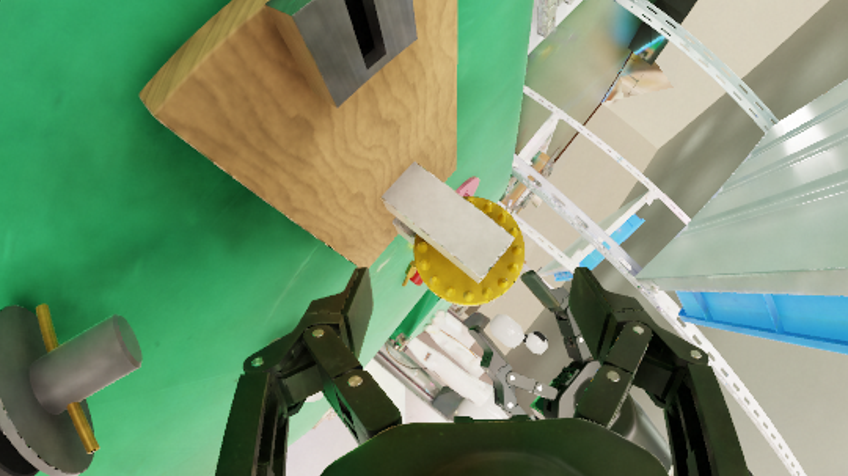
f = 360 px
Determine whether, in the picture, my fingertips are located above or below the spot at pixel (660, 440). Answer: above
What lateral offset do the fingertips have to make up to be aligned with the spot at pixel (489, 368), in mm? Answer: right 20 millimetres
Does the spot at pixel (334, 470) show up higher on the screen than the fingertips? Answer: no
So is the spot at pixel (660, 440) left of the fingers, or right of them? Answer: right
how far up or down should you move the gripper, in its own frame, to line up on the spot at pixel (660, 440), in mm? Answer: down 189 millimetres
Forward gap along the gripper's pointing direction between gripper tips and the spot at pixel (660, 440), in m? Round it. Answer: 0.02 metres
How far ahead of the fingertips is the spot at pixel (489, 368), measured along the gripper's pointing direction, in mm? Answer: 55 millimetres
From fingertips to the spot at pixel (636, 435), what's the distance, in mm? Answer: 230 millimetres
